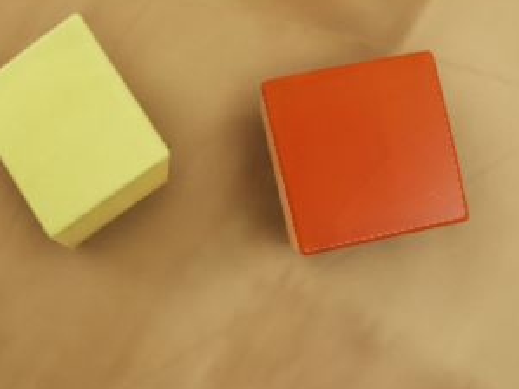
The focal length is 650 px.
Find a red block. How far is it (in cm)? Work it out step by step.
Position in the image: (335, 184)
Opposite edges: (274, 170), (451, 132)
Span in the image = sqrt((451 - 274)^2 + (170 - 132)^2) = 181 px
Actual span: about 3.3 cm
Depth = focal length * actual span / span in the image = 650 * 3.3 / 181 = 11.9 cm
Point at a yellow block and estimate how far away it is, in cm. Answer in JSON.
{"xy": [51, 112], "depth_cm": 11.3}
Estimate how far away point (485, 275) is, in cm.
14.5
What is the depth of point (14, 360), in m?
0.146
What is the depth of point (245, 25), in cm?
14.0
